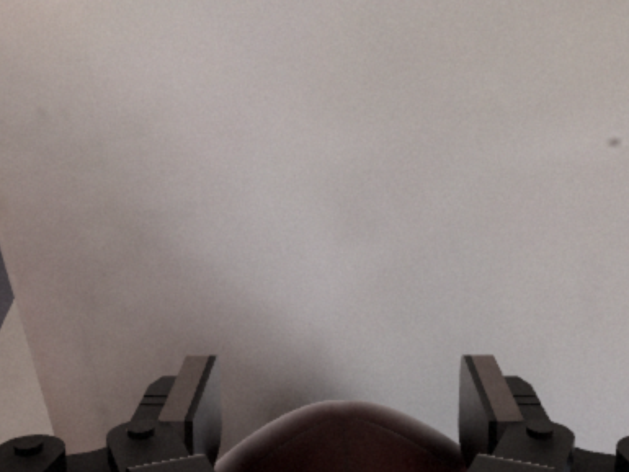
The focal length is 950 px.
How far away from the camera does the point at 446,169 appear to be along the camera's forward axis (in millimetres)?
235

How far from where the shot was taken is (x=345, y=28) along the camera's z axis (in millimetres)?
215

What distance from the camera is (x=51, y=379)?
278 millimetres

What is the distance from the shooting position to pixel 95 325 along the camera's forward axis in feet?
0.874

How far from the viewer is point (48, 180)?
240 millimetres

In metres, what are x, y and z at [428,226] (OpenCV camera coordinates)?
(0.029, -0.003, 0.245)

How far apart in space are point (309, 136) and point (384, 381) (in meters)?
0.083

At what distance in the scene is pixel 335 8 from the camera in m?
0.213

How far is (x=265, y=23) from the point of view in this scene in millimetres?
215

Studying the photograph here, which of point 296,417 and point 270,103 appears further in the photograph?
point 270,103

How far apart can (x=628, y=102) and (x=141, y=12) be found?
0.115 meters

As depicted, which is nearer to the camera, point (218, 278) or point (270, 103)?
point (270, 103)

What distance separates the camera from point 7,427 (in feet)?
4.361

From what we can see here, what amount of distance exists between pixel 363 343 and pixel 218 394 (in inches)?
2.64

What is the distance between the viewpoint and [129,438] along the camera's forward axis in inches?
6.59

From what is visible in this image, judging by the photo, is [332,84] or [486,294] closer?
[332,84]

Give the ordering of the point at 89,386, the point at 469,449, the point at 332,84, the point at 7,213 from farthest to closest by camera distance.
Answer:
1. the point at 89,386
2. the point at 7,213
3. the point at 332,84
4. the point at 469,449

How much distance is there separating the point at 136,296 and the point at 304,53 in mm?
85

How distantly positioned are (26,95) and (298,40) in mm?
66

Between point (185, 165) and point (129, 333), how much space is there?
0.058 metres

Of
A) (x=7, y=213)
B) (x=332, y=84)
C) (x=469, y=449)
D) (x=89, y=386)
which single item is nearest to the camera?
(x=469, y=449)

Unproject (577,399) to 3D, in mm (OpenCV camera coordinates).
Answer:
(77, 48, 278)

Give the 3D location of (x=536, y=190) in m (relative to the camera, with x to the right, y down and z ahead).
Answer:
(0.056, -0.011, 0.238)
